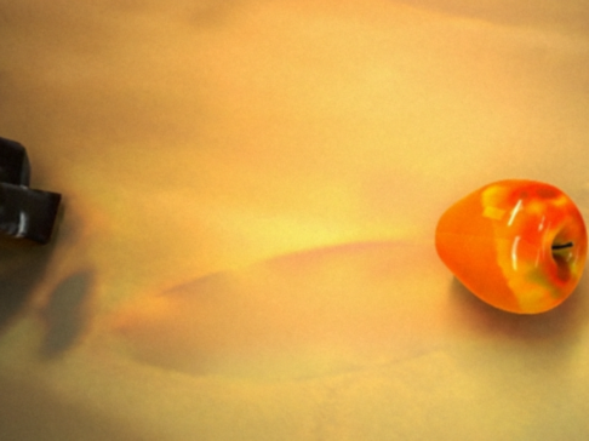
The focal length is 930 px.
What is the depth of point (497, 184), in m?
0.55
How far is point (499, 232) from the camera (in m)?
0.52
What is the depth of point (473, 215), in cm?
53.8
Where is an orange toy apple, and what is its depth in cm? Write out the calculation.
Pixel: (519, 223)
Opposite edges: (469, 194), (569, 294)
Size in pixels = √((569 - 469)² + (294 - 194)²) = 141 px
Real size ≈ 8.2 cm
Distance = focal length × real size / size in pixels = 930 × 8.2 / 141 = 54.1 cm
